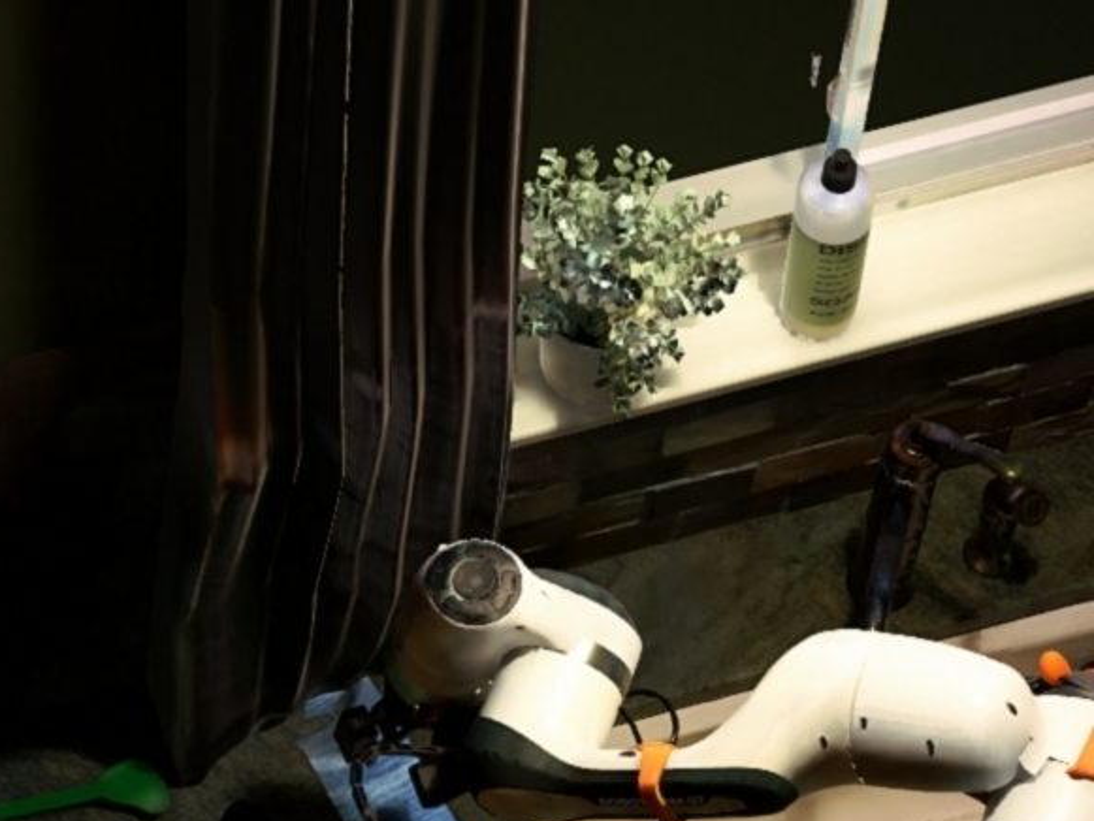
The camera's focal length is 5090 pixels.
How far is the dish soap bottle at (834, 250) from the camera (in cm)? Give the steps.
True size ≈ 6.2 cm
Opposite edges: (788, 243), (866, 256)
Size in pixels = √((866 - 788)² + (256 - 243)²) = 79 px
Distance from the camera = focal length · true size / size in pixels = 5090 · 6.2 / 79 = 399.5 cm
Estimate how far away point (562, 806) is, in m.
3.737
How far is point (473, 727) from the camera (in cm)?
376.7
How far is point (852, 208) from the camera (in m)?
3.982
